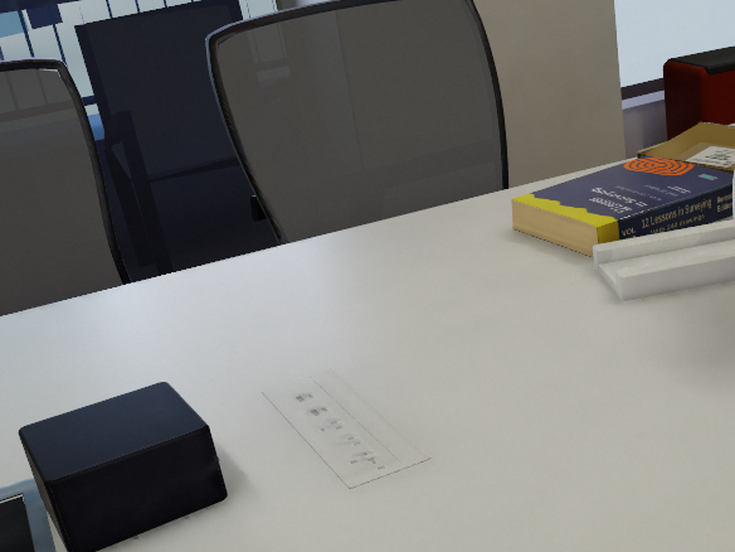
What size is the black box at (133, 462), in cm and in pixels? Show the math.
Physical size ≈ 12.9 cm
Endpoints: (40, 496), (211, 435)
Apparent size = √((211 − 40)² + (496 − 435)²) = 182 px
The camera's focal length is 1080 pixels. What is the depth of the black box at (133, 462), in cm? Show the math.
Depth = focal length × physical size ÷ apparent size = 1080 × 12.9 ÷ 182 = 76.5 cm
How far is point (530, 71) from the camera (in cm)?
290.3
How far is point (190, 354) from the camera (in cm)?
113.9
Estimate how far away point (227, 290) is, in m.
1.319
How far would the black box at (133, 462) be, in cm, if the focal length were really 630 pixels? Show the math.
Depth = focal length × physical size ÷ apparent size = 630 × 12.9 ÷ 182 = 44.7 cm
